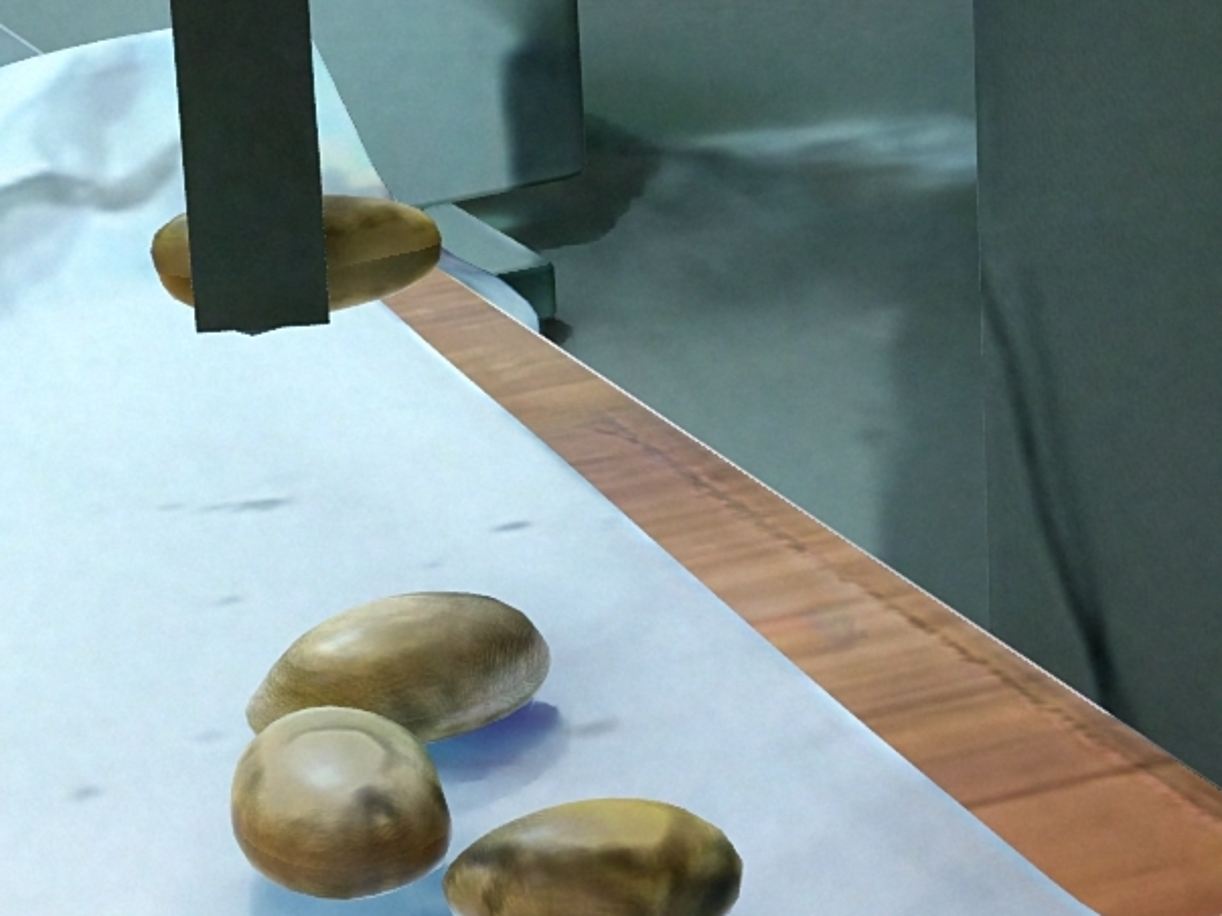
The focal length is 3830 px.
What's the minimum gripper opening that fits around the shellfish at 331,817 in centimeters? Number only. 4.0
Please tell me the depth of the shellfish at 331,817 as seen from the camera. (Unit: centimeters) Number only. 67.7
